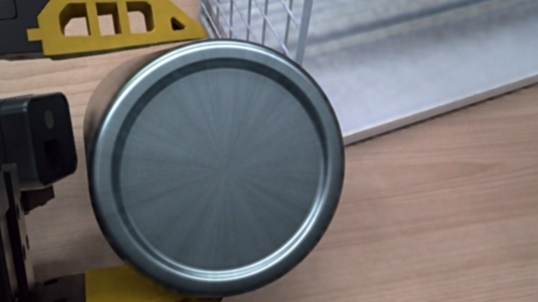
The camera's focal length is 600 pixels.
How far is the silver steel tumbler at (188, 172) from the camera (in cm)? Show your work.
Real size ~ 8.5 cm
Endpoints: (88, 189), (344, 146)
Size in the image = sqrt((344 - 88)**2 + (189 - 146)**2) = 260 px
Distance from the camera = focal length * real size / size in the image = 600 * 8.5 / 260 = 19.6 cm
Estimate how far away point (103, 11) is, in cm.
22.5
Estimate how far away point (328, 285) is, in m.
0.33
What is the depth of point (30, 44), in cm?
18.4
